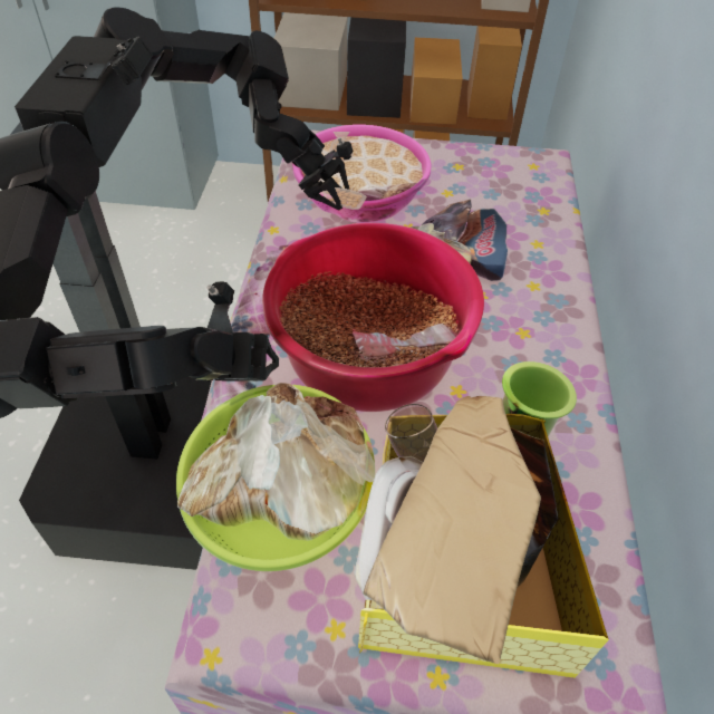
The depth of the bright green plastic container seen at [543, 396] is 125 cm.
The distance from the bright green plastic container seen at [543, 396] to the spot at [208, 436] is 61 cm.
The camera's distance to the large pink bowl seen at [414, 264] comes out to 145 cm.
In this image, the depth of the brown cardboard sheet seen at [436, 558] is roughly 90 cm.
From the camera's viewpoint, the closer of the spot at [208, 436] and the spot at [424, 468] is the spot at [424, 468].
